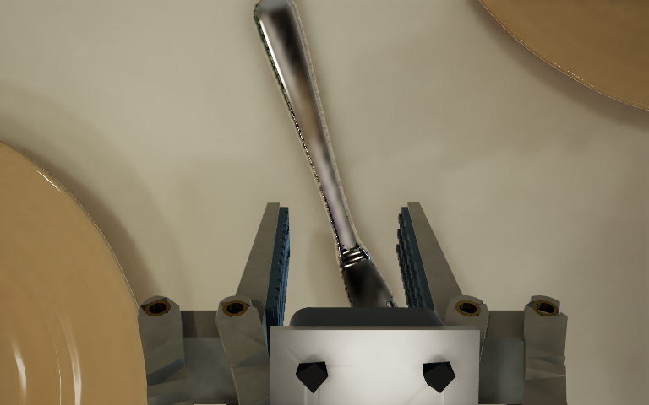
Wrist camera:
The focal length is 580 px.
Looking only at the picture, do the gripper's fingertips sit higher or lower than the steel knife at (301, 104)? lower
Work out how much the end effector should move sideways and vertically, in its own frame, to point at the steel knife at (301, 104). 0.016 m to the left and 0.026 m up
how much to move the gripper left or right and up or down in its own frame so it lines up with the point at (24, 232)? 0.121 m to the left and 0.012 m down
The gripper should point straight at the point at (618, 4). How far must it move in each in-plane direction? 0.111 m to the right and 0.063 m up
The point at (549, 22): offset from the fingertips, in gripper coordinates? 0.081 m to the right, 0.058 m up and 0.060 m forward
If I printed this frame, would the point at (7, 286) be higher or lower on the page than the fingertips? lower
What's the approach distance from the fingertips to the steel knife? 0.056 m
